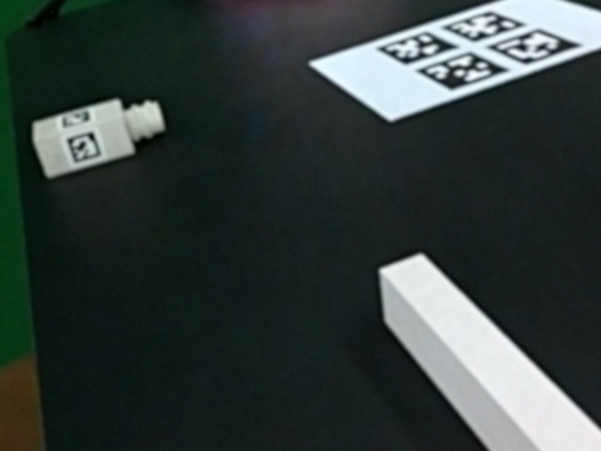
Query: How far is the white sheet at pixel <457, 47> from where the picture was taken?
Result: 564 mm.
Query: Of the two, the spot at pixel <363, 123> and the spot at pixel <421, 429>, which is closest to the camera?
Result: The spot at pixel <421, 429>.
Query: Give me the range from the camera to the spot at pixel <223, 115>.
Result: 530 mm.
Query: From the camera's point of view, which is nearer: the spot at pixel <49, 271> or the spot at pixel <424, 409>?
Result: The spot at pixel <424, 409>.
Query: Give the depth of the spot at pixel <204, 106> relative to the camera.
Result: 548 mm.
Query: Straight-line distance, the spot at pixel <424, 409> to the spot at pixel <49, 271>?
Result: 223 mm.
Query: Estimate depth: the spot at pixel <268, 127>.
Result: 503 mm.
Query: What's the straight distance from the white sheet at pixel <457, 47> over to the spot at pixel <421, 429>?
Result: 365 mm.
